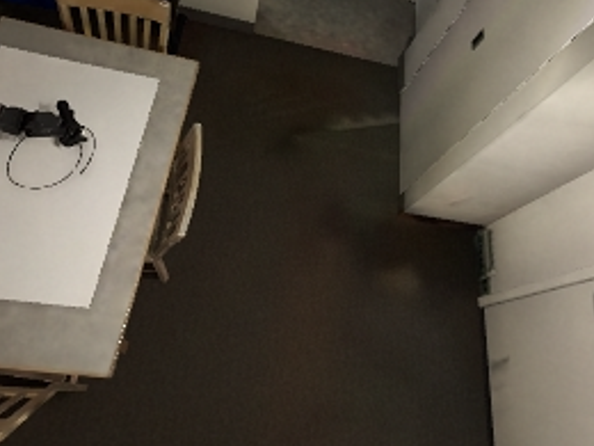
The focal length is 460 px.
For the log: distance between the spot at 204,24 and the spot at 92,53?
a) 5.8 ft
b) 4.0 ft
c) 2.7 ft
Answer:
b)
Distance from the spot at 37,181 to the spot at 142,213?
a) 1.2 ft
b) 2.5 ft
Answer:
a)
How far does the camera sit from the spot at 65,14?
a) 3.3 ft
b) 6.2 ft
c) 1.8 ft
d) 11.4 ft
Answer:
b)
